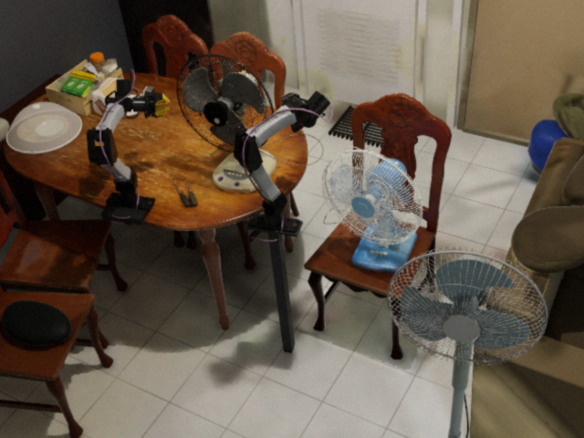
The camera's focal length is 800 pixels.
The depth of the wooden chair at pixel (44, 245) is three hundred sixty centimetres.
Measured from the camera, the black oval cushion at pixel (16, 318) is three hundred seventeen centimetres away.
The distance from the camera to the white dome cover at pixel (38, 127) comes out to three hundred sixty centimetres.
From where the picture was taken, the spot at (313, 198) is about four hundred thirty-eight centimetres away.
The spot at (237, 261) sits four hundred five centimetres from the camera.
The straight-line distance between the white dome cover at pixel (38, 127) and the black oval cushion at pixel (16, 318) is ninety-two centimetres.
